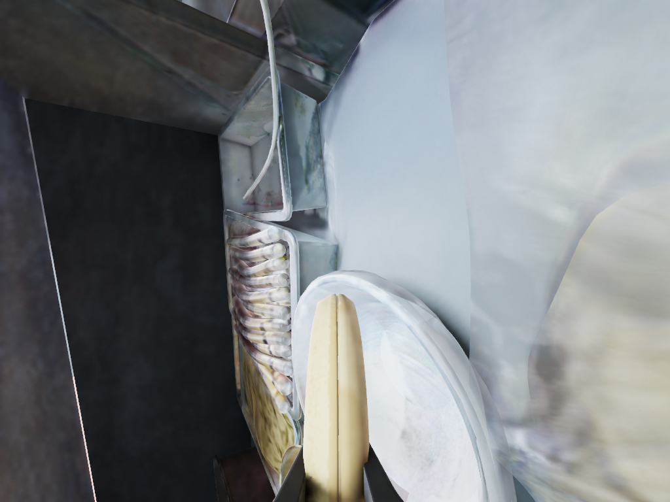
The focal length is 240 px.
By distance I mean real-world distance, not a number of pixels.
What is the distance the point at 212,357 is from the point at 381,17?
0.673m

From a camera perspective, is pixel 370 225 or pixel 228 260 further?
pixel 228 260

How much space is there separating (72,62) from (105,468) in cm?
70.2

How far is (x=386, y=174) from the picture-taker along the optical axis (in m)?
0.203

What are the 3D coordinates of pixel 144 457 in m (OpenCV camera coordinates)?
(-0.414, 0.450, 0.513)

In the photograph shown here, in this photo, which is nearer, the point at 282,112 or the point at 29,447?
the point at 282,112

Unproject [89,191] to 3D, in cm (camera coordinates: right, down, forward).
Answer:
(-42.2, -10.2, 40.4)

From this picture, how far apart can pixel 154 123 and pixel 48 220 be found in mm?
236

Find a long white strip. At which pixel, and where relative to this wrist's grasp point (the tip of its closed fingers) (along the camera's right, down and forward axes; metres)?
[264, 4], offset (-0.050, -0.264, 0.066)

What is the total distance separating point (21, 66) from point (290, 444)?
1.789 feet

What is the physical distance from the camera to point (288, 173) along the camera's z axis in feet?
0.745

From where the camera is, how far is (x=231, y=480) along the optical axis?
0.386m

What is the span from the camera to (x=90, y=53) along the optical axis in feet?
0.797

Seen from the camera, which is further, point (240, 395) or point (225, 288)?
point (225, 288)

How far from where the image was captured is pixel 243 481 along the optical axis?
0.388 m

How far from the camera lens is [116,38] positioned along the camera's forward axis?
8.67 inches

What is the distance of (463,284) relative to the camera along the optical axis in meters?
0.159

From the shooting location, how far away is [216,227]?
0.532 m
